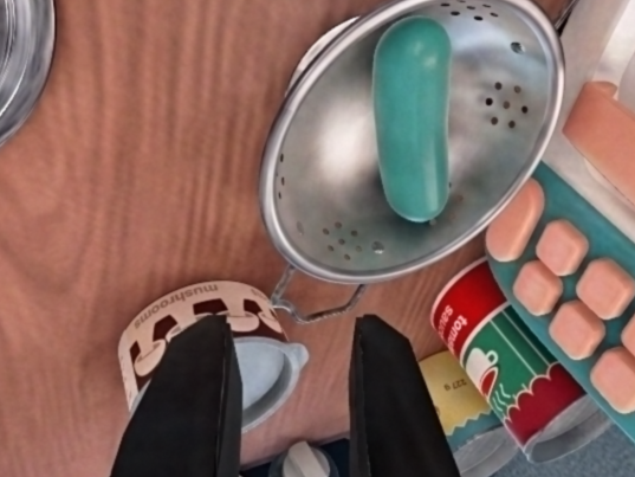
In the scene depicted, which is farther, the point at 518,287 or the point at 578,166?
the point at 518,287

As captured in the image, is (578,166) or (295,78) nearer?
(295,78)

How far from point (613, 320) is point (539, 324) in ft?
0.112

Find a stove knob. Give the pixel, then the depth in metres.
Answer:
[308,463], 0.318 metres

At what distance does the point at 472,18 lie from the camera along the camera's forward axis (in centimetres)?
15.9

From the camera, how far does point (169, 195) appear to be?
185 mm

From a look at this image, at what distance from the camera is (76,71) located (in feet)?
0.484

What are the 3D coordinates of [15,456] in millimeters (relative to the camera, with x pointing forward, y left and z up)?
(239, 129, -93)

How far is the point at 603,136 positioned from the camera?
0.586 ft

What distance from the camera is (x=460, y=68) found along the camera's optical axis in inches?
7.07

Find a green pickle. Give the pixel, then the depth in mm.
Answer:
(408, 94), 155 mm

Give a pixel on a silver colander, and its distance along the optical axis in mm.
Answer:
(336, 124), 182 mm

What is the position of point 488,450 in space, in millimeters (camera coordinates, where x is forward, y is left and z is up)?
(336, -104, -128)

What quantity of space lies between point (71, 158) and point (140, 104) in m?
0.026

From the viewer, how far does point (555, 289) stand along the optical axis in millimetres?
210

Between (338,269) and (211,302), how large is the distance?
0.055 metres

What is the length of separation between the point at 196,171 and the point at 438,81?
81 mm

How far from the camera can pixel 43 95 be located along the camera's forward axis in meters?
0.148

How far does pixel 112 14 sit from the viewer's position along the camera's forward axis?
14.2 cm

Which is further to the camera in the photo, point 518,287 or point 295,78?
point 518,287
